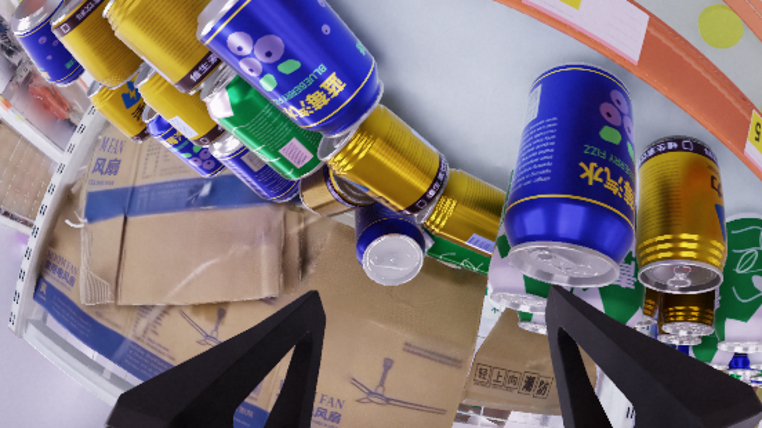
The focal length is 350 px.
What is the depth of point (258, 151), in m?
0.24
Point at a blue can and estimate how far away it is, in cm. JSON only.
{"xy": [282, 7], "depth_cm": 12.8}
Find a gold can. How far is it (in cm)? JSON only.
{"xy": [377, 140], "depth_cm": 23.0}
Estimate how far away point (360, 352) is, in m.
0.35
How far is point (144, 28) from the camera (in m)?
0.12
